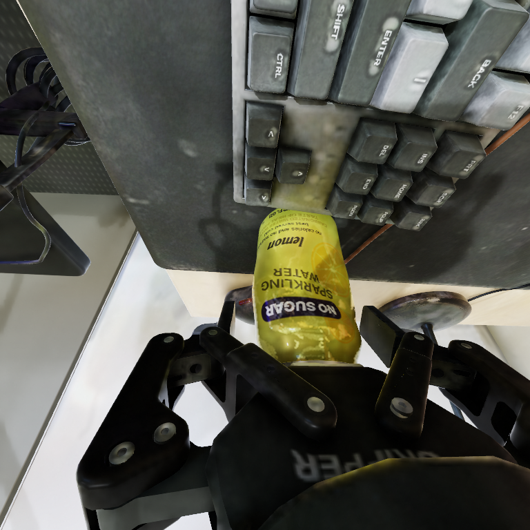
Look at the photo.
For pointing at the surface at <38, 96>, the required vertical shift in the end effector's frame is up.
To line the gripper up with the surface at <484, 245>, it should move 19.1 cm right and 3.5 cm up.
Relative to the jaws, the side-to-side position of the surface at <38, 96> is 31.1 cm left.
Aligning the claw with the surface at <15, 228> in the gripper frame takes 30.0 cm left and 4.7 cm up.
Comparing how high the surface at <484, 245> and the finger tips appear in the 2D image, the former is higher.
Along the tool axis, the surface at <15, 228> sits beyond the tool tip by 11.6 cm.
